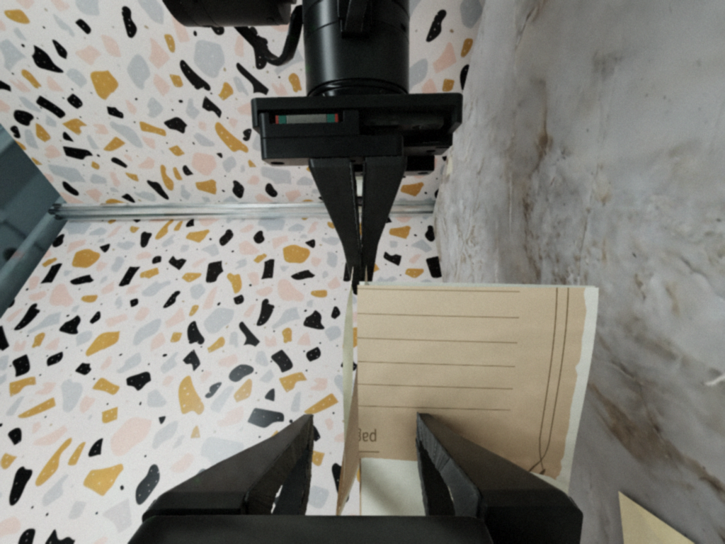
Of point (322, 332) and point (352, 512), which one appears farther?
point (322, 332)

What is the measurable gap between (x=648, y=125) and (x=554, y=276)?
12.4 cm

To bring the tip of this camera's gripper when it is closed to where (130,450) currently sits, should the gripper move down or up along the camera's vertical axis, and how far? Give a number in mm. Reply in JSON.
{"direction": "down", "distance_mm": 221}

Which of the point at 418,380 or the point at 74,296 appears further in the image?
the point at 74,296

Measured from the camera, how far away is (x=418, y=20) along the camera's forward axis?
49.2 centimetres

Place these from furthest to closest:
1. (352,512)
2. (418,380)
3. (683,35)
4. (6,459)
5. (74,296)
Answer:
(74,296)
(6,459)
(352,512)
(683,35)
(418,380)

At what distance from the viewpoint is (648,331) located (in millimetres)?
179

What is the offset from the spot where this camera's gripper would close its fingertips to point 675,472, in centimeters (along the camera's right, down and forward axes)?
(16.4, 3.5, 2.5)

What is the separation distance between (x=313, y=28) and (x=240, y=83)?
0.529 metres

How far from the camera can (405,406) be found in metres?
0.134

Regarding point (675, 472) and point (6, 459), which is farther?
point (6, 459)

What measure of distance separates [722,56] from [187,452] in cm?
69.6

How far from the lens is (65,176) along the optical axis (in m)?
0.756

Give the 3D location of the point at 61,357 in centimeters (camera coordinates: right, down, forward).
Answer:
(-58.2, 16.5, 60.2)

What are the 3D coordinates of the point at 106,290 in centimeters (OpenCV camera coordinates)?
(-56.4, 4.1, 68.7)

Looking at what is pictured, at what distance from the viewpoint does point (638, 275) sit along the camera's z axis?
0.608 ft

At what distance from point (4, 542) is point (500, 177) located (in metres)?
0.840

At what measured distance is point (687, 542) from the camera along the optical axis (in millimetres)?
156

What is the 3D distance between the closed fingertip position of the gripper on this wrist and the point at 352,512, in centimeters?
42.4

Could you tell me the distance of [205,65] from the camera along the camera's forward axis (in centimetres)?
55.9

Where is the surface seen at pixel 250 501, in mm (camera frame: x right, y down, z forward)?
(-24, 49, 66)

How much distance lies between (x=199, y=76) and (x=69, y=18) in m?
0.201

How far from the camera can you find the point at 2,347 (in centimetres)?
61.6

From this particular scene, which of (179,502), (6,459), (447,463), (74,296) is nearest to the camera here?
(179,502)

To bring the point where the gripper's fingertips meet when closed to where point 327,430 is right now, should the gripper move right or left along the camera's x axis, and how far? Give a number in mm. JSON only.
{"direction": "left", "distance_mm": 59}

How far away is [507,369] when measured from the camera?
4.97 inches

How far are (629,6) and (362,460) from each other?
0.300 meters
